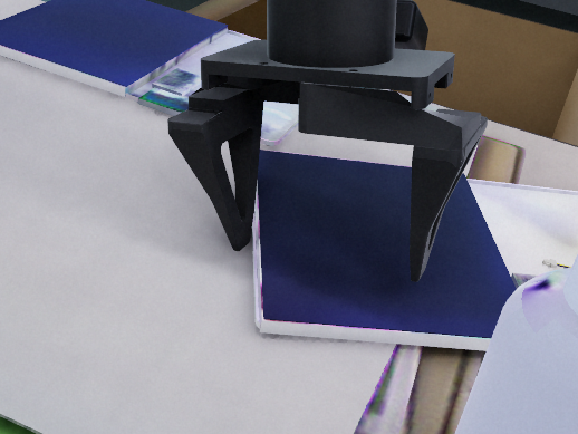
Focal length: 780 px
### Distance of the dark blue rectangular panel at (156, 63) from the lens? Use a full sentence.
From where the picture was taken, the dark blue rectangular panel at (156, 63) is about 55.4cm away.

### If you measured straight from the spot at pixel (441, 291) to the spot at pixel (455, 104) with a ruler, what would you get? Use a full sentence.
Measured in 3D, the distance from the spot at pixel (441, 291) to the spot at pixel (455, 104) is 85.6cm.

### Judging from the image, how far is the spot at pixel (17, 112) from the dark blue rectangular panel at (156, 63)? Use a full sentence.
A string stretched from the spot at pixel (17, 112) to the dark blue rectangular panel at (156, 63) would measure 10.9cm.

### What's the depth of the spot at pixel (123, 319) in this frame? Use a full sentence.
The distance from the camera to the spot at pixel (123, 319) comes out to 35.0cm.

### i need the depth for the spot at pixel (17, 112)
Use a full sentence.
The spot at pixel (17, 112) sits 48.8cm from the camera.

